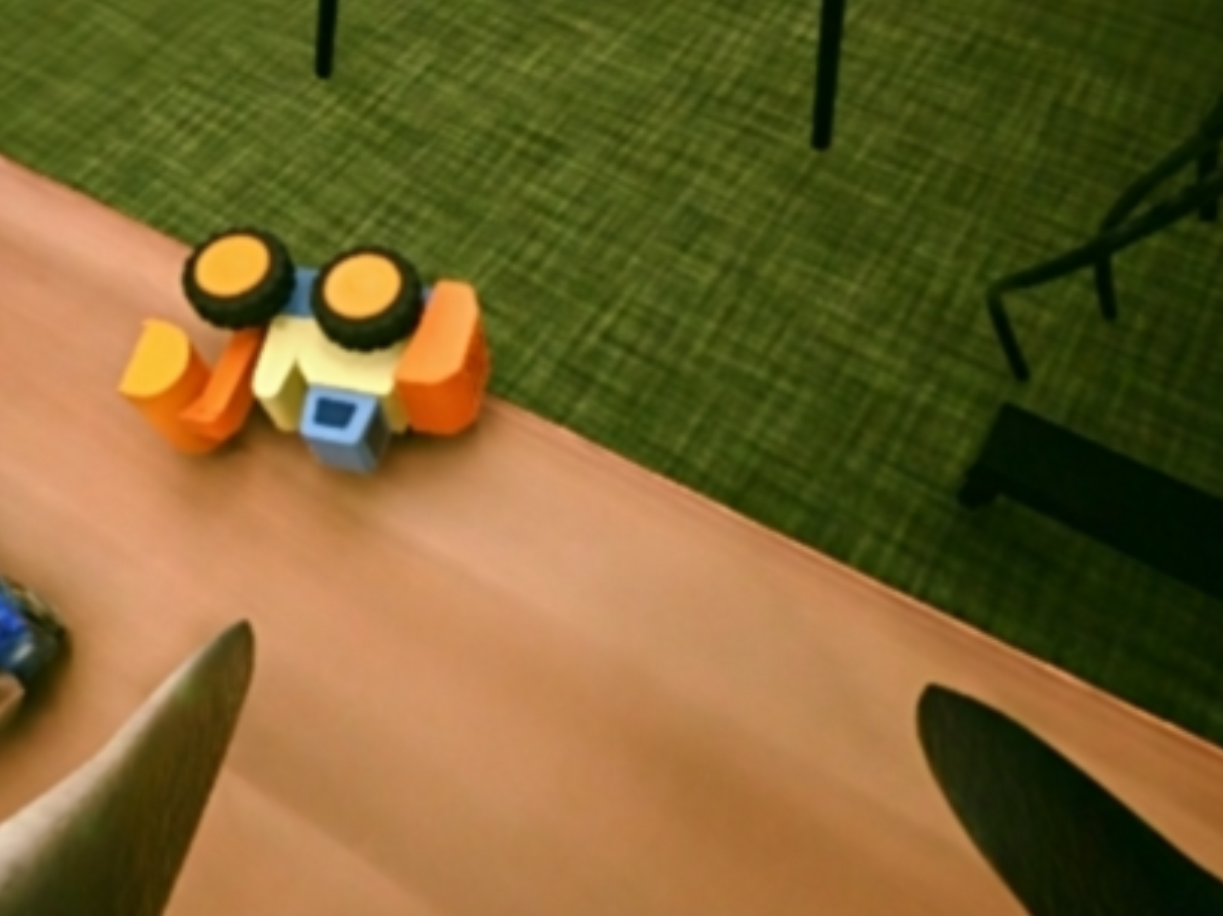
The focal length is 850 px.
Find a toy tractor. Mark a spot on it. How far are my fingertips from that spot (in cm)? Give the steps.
Where the fingertips would meet: at (576, 693), depth ~ 12.0 cm
Toy tractor: at (402, 359), depth ~ 25.0 cm
Forward = object depth - fingertip depth = 25.0 - 12.0 = 13.0 cm
Right of the fingertips ~ -4.2 cm
Down from the fingertips ~ -5.1 cm
Straight-line distance = sqrt(forward**2 + right**2 + down**2) = sqrt(13.0**2 + (-4.2)**2 + (-5.1)**2) = 14.6 cm
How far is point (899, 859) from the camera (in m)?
0.22
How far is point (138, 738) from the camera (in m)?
0.08
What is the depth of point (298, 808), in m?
0.23
